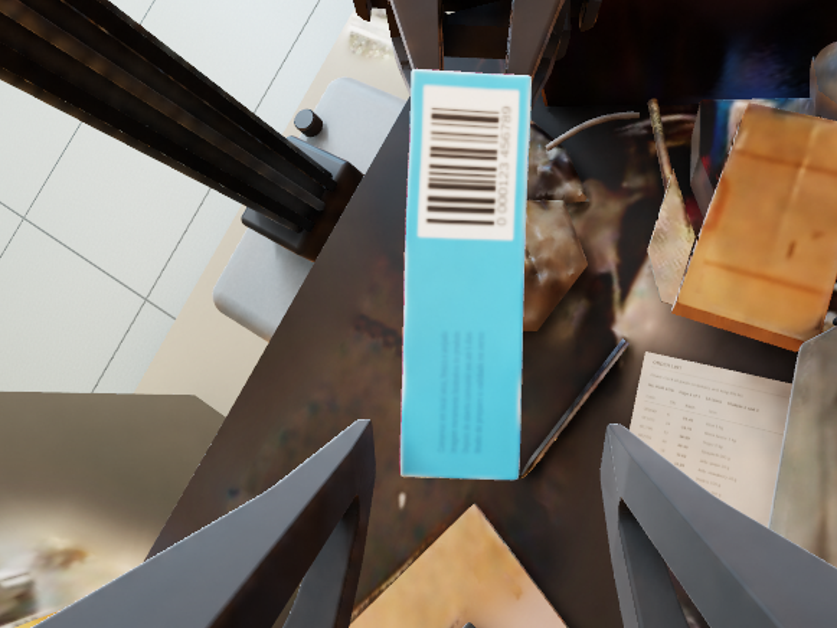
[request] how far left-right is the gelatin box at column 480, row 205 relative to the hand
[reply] left: 0.2 cm
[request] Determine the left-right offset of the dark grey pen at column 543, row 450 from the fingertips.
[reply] right: 5.1 cm
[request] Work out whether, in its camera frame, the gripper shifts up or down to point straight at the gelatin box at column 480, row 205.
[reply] up
